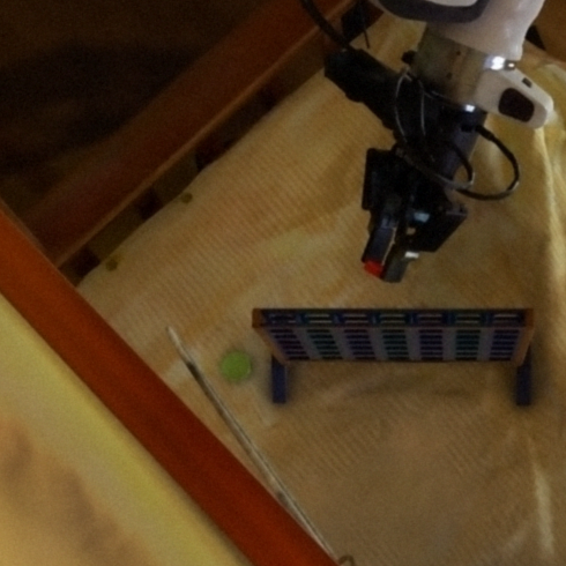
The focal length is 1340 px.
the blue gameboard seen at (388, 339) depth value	1.3 m
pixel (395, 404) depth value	1.4 m
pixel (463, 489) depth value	1.4 m
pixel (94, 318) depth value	0.5 m
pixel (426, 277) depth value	1.5 m
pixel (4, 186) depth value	2.5 m
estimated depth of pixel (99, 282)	1.5 m
